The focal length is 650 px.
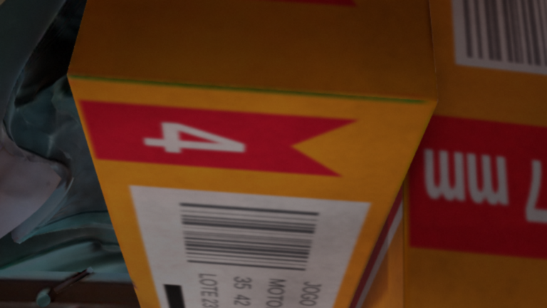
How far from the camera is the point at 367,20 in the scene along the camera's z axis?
101mm

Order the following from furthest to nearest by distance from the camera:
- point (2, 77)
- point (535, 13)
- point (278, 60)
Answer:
1. point (2, 77)
2. point (535, 13)
3. point (278, 60)

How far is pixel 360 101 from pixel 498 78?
59mm

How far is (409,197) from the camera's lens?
128 millimetres

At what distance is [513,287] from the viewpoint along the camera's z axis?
0.123 m

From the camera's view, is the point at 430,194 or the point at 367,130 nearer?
the point at 367,130

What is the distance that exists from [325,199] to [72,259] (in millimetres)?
360

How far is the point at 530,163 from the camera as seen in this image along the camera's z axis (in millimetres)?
133

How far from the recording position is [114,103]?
0.098 m

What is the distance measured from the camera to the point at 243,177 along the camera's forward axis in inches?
4.47

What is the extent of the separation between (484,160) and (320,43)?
53 millimetres

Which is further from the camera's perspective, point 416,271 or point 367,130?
point 416,271

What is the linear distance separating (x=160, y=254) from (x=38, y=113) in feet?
0.699

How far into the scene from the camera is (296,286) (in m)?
0.154

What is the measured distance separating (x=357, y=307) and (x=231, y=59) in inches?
3.84

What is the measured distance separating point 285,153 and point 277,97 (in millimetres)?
15

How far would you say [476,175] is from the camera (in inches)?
5.16

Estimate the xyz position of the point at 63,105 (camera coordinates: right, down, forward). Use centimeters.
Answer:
(-10.0, -2.3, 31.3)

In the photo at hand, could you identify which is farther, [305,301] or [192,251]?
[305,301]

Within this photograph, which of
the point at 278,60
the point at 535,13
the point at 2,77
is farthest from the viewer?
the point at 2,77

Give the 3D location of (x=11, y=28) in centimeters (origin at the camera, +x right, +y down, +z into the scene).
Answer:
(-15.1, -7.2, 37.7)

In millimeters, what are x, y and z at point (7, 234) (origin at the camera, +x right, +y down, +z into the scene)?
(-159, 48, 391)

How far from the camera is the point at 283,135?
102 millimetres
